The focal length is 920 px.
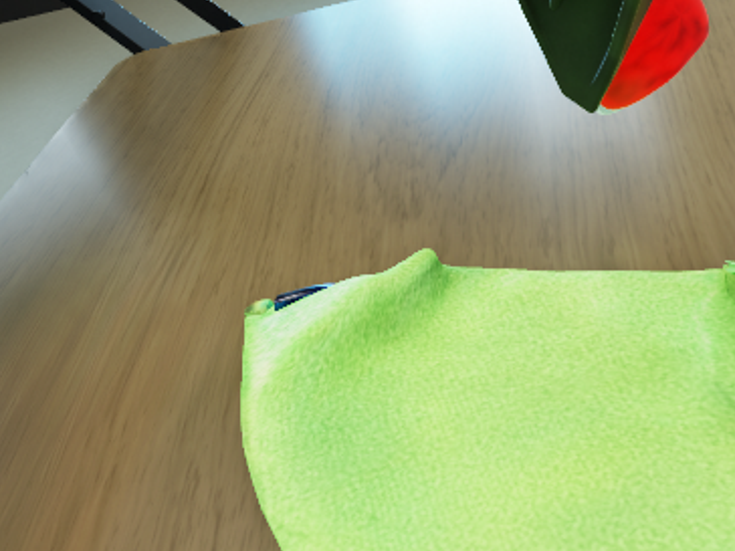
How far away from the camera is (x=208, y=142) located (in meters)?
0.52

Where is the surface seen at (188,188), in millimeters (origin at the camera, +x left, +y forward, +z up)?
(87, 475, 43)

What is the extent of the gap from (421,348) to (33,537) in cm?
13.6

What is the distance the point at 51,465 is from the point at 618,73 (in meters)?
0.23

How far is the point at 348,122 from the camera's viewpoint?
0.48 meters

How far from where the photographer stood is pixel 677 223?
1.069 feet

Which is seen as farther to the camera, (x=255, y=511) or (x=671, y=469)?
(x=255, y=511)

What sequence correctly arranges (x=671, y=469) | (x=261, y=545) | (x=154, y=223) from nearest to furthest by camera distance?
(x=671, y=469) → (x=261, y=545) → (x=154, y=223)

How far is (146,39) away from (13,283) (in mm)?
315

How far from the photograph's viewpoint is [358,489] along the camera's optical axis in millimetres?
265

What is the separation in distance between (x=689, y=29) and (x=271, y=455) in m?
0.18

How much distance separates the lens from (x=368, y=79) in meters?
0.53

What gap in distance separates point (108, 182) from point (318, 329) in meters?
0.24

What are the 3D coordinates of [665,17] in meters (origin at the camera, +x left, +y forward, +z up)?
(-0.089, 0.270, 0.077)

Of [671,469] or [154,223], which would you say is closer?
[671,469]

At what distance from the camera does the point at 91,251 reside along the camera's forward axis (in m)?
0.45

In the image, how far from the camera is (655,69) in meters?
0.27

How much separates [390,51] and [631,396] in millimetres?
341

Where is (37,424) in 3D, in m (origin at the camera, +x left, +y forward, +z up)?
(0.118, 0.345, -0.055)

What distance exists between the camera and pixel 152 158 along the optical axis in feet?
1.71

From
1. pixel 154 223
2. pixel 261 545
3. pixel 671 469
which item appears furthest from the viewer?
pixel 154 223

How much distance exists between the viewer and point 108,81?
0.66 metres

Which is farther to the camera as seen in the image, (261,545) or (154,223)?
(154,223)
